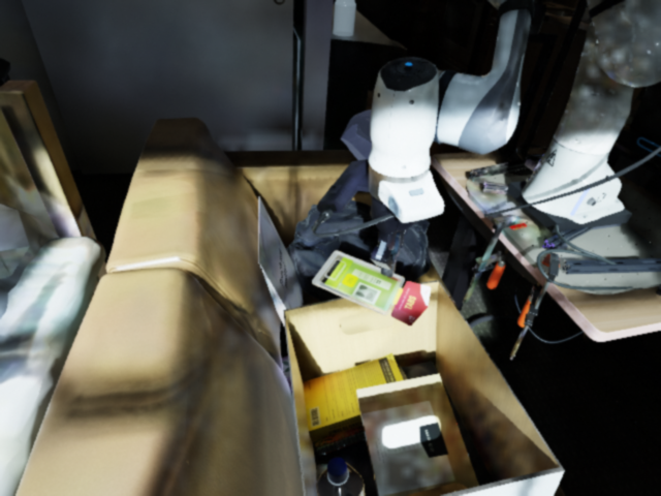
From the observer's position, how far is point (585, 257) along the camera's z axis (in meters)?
0.853

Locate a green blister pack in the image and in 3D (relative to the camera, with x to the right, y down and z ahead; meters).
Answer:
(371, 281), at (0.072, 0.059, 0.720)

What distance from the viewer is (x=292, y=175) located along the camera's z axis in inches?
47.78

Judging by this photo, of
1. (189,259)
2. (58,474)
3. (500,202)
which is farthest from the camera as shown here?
(500,202)

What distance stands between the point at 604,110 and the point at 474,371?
0.543m

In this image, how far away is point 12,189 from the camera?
0.774 metres

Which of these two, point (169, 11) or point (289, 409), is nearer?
point (289, 409)

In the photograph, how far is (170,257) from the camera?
62.0cm

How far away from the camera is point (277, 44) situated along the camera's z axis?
2.139 meters

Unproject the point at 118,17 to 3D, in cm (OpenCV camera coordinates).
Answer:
(-100.7, -109.5, 194.3)

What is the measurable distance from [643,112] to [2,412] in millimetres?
1518

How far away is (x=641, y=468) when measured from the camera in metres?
1.273

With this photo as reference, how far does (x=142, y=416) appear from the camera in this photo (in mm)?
419

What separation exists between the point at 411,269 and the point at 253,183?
52.4cm

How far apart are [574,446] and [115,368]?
1425mm

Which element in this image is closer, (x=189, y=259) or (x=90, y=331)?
(x=90, y=331)

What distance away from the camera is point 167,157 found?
0.871 metres

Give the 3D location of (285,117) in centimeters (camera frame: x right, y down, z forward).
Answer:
(-26.2, -76.2, 238.9)
